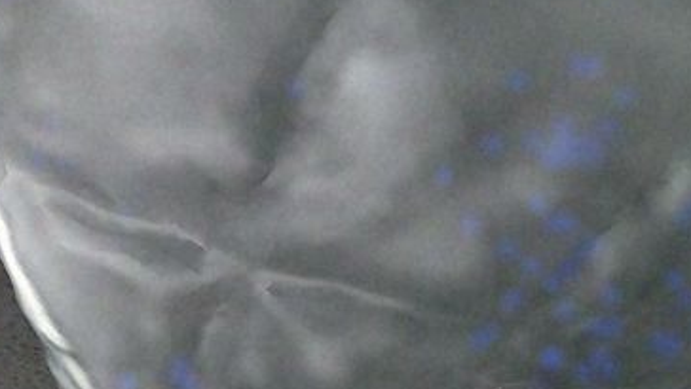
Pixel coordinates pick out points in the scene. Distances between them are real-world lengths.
| the spot at (x=181, y=304) → the spot at (x=614, y=21) length | 5.4 cm. |
| the spot at (x=278, y=69) distance from viewpoint | 4.5 cm. |
| the spot at (x=73, y=67) depth value | 4.1 cm. |
| estimated 3D distance, the spot at (x=278, y=69) to the spot at (x=73, y=67) | 1.9 cm. |
| distance camera to the spot at (x=215, y=152) | 4.7 cm. |
| distance the spot at (x=409, y=73) to the spot at (x=285, y=300) | 3.0 cm. |
| lens-to-spot at (x=409, y=73) distance | 4.6 cm. |
